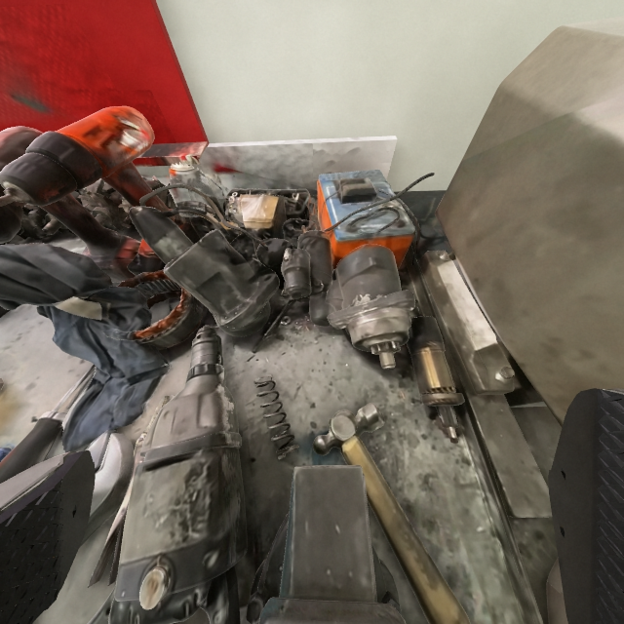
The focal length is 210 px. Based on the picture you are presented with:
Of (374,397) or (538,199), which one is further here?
(374,397)

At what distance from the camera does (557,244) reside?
167 mm

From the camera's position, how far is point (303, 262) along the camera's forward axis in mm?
295

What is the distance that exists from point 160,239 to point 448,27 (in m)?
0.56

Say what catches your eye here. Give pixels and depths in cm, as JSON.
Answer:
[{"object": "hammer", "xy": [396, 521], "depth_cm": 20.6}, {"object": "grey electric drill", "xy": [198, 535], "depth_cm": 16.5}, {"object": "dark blue rag", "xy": [31, 272], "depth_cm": 22.1}, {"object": "grey starter motor", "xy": [372, 322], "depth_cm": 25.7}]

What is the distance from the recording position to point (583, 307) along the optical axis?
6.09 inches

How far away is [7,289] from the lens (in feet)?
0.73

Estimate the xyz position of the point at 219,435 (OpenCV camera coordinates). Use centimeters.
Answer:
(-9.4, 12.6, 21.2)

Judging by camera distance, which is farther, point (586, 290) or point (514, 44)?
point (514, 44)

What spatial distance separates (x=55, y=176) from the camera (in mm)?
209

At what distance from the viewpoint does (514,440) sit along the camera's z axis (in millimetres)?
243

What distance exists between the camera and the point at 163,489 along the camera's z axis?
0.18 m

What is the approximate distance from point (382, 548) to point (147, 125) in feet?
1.99

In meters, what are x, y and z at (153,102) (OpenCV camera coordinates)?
(-0.294, -0.388, 0.385)

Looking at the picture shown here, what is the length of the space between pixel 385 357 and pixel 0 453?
48.6 cm

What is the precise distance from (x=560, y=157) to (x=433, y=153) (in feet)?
1.33

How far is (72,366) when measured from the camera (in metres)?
0.32

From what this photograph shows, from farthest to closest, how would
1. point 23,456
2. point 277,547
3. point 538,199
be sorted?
point 23,456, point 277,547, point 538,199
